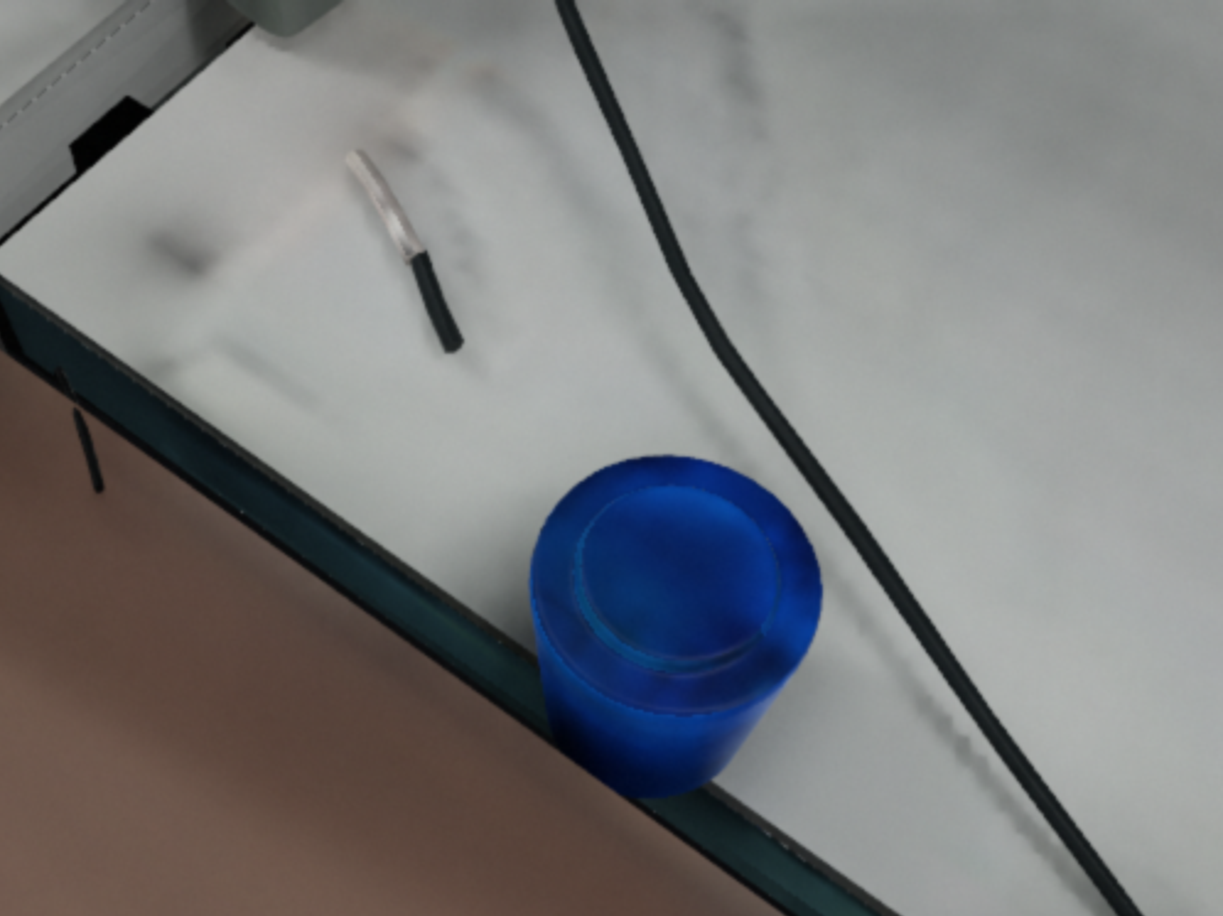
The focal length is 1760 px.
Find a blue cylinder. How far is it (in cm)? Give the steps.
Pixel: (656, 642)
Opposite edges: (540, 531), (773, 700)
Apparent size = sqrt((773 - 540)^2 + (700 - 531)^2) = 288 px
True size: about 3.5 cm
Depth = focal length * true size / apparent size = 1760 * 3.5 / 288 = 21.4 cm
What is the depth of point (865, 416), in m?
0.263
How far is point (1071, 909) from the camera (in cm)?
22.8
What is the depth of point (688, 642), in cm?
20.7
